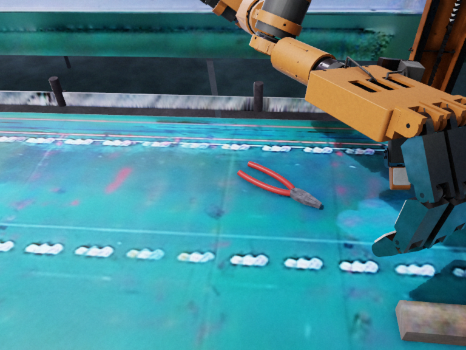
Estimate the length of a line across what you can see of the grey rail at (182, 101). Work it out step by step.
Actual size: about 42.3 cm
Edges: (64, 98), (253, 103)
Size in the image = sqrt((253 - 64)^2 + (103 - 98)^2) = 189 px
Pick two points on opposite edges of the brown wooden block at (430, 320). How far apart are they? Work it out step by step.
Actual size: about 4.7 cm
Edges: (429, 342), (432, 302)
Size in the image = sqrt((432 - 429)^2 + (342 - 302)^2) = 40 px
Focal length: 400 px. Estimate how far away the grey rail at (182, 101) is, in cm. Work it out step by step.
Depth = focal length * actual size / size in the image = 400 * 42.3 / 189 = 89.5 cm
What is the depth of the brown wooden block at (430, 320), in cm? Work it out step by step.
Depth = focal length * actual size / size in the image = 400 * 4.7 / 40 = 47.0 cm
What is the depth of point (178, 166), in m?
0.722
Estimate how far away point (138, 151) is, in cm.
75.5
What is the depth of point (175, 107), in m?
0.896
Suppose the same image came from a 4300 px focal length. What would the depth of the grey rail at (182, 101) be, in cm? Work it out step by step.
Depth = focal length * actual size / size in the image = 4300 * 42.3 / 189 = 962.4 cm
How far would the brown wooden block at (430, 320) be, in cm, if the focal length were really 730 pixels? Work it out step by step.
Depth = focal length * actual size / size in the image = 730 * 4.7 / 40 = 85.8 cm
